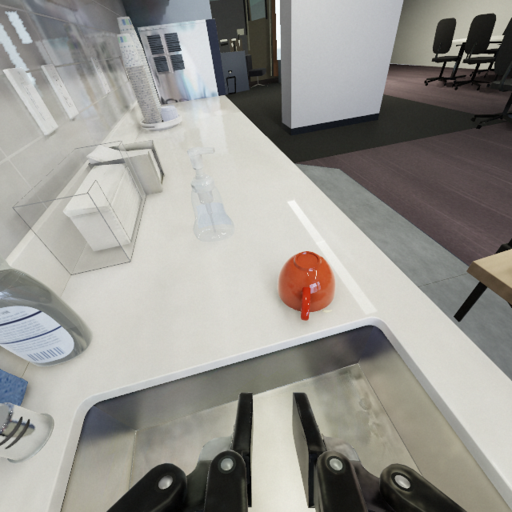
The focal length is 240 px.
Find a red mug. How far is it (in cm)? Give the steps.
Position in the image: (311, 282)
Edges: (285, 262), (328, 305)
Size in pixels = sqrt((328 - 285)^2 + (305 - 262)^2) = 61 px
Physical size: about 9.1 cm
Distance from the camera = focal length * physical size / size in pixels = 240 * 9.1 / 61 = 35.8 cm
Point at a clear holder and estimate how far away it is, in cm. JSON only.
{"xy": [60, 221], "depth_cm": 40.7}
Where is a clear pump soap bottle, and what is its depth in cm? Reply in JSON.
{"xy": [210, 217], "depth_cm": 47.5}
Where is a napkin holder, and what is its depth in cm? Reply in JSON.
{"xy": [149, 177], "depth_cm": 68.4}
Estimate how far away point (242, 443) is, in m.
0.090
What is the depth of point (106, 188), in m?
0.526
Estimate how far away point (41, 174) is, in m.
0.482
